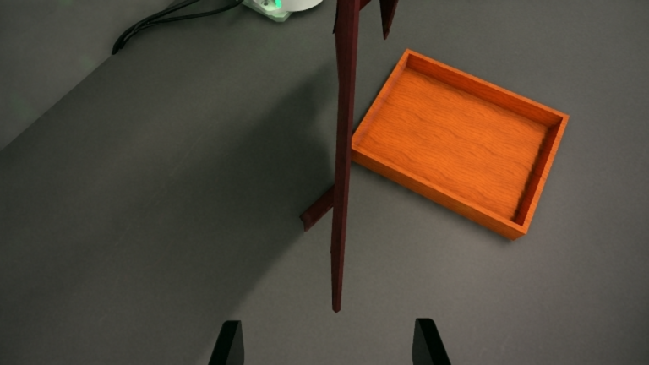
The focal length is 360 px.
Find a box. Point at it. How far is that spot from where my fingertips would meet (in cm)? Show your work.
Where the fingertips would meet: pixel (327, 325), depth ≈ 14.8 cm
Box: pixel (454, 111), depth ≈ 63.4 cm
Forward = object depth - fingertip depth = 63.4 - 14.8 = 48.6 cm
Right of the fingertips ≈ 22.4 cm
Down from the fingertips ≈ -18.1 cm
Total distance = sqrt(forward^2 + right^2 + down^2) = sqrt(48.6^2 + 22.4^2 + (-18.1)^2) = 56.5 cm
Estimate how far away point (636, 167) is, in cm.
59.4
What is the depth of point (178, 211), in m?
0.574
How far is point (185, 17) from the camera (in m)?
0.705
